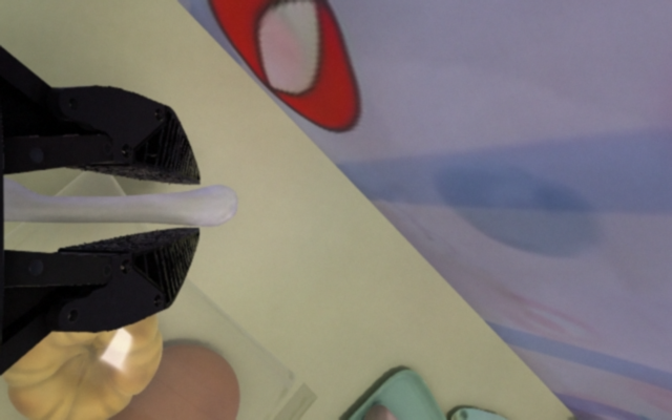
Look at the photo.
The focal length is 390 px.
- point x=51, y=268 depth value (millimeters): 98
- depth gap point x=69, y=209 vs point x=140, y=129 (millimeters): 53
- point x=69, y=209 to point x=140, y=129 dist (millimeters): 85
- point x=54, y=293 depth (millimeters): 107
